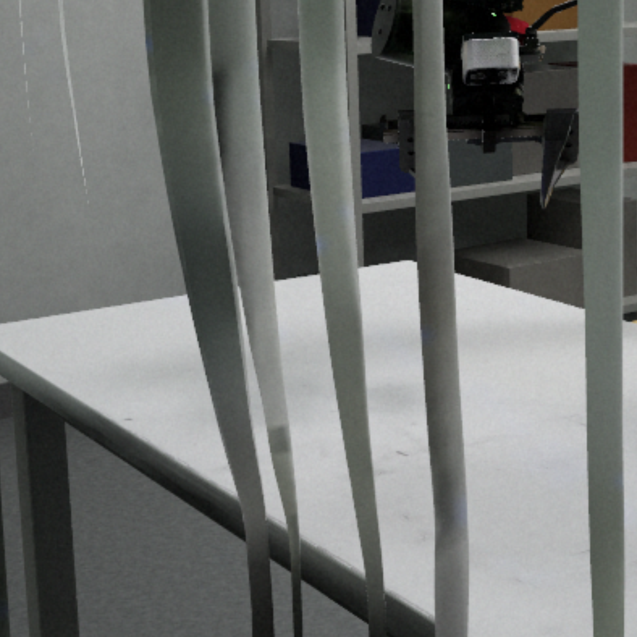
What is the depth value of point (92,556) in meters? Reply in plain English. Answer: Point (92,556) has a depth from the camera of 2.9 m.
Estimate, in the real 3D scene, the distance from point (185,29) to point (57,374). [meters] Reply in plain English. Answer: As the crow flies, point (185,29) to point (57,374) is 0.5 m.
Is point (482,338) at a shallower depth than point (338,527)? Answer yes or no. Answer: no
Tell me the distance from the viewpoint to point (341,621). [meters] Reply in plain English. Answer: From the lens, point (341,621) is about 2.6 m away.
